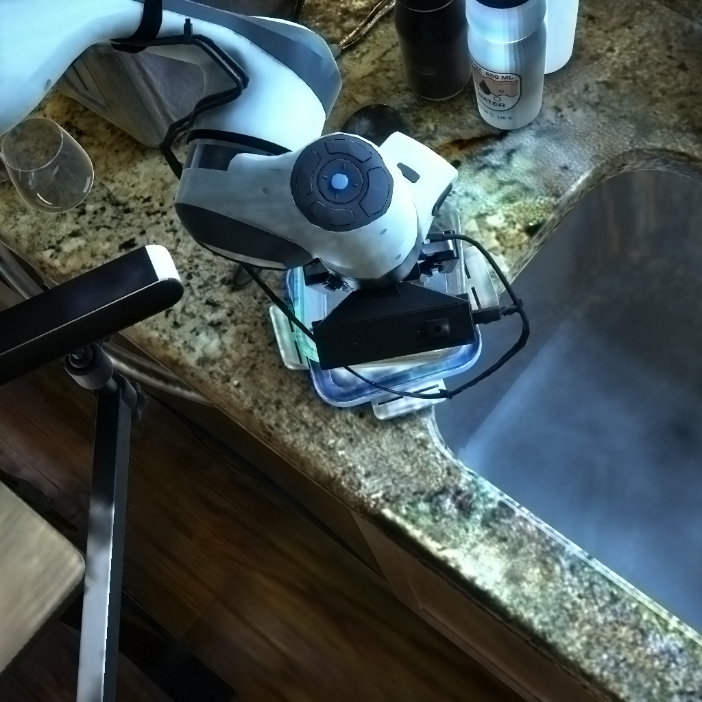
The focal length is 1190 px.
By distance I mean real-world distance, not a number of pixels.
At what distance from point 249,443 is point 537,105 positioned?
750 millimetres

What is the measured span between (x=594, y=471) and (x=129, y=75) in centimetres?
66.5

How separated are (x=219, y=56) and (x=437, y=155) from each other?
0.218 meters

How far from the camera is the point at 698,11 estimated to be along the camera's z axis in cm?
124.6

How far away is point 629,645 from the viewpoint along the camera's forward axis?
1.026 metres

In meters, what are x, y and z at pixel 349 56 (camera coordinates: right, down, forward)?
(-0.002, -0.325, 1.312)

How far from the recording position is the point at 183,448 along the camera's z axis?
2.148 meters

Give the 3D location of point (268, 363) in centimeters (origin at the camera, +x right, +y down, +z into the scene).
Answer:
(-8.2, 1.3, 118.0)

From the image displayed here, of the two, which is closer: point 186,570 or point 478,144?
point 478,144

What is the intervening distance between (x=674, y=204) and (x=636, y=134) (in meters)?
0.129

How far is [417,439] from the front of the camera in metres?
1.127

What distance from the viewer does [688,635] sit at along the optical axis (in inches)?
40.24

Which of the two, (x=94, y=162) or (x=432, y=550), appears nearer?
(x=432, y=550)

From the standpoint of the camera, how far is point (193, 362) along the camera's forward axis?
1193 mm

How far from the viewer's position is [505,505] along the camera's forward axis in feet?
3.574

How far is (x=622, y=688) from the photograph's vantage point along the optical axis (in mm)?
1013

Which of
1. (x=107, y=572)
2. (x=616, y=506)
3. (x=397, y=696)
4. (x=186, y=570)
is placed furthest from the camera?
(x=186, y=570)

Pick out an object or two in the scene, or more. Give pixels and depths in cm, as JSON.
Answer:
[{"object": "dinner knife", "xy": [365, 26], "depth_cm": 131.6}, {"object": "clear wine glass", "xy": [46, 155], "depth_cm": 130.1}, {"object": "white water bottle", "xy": [495, 68], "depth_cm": 114.2}]
